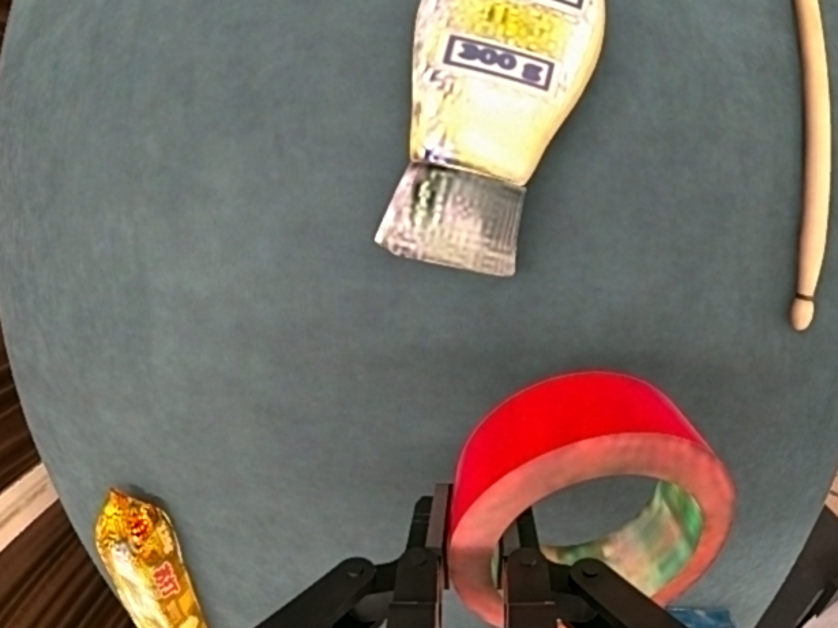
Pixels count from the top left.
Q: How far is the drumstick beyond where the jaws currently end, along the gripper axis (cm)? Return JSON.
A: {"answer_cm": 5.8}
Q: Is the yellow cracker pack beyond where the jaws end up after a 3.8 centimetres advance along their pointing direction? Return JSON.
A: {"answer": false}
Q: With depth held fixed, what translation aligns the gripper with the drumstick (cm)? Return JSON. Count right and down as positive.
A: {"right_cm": 18.6, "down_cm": -18.0}
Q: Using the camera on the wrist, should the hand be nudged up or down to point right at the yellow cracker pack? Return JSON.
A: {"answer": "down"}
